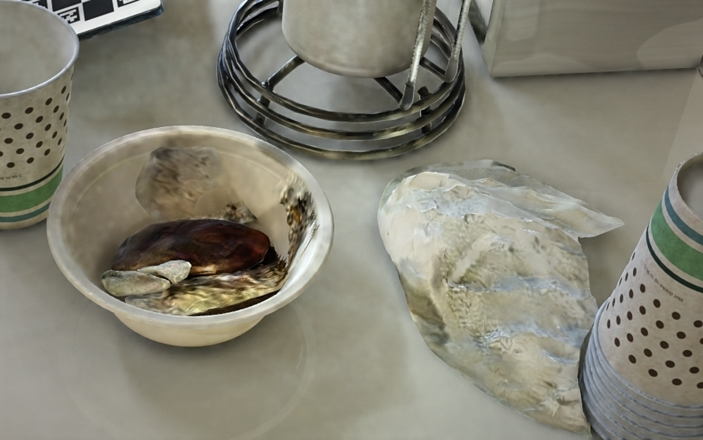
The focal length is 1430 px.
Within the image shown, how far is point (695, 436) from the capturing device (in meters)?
0.75

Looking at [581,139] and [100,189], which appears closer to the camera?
[100,189]

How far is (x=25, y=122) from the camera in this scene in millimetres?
780

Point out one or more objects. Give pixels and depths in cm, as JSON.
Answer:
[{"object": "white bowl", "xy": [162, 161], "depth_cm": 83.8}]

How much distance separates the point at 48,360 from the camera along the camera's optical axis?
30.68 inches

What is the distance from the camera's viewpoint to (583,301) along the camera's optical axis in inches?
31.58

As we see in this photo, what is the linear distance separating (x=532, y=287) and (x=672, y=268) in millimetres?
124

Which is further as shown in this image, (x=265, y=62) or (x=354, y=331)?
(x=265, y=62)

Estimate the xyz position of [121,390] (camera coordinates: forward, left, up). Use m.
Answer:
(0.770, 0.124, -0.091)

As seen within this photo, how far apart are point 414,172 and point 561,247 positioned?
135 mm

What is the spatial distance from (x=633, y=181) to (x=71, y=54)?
368 millimetres

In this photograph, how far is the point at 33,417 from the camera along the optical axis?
2.466 ft

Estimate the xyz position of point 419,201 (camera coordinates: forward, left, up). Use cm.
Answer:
(83.6, -4.0, 1.1)

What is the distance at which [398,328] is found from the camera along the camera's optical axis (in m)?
0.82

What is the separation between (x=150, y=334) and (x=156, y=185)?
10.4 cm

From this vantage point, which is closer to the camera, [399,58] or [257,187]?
[257,187]

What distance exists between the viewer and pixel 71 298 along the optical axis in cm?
81.3

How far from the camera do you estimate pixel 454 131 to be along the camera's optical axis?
0.95 m
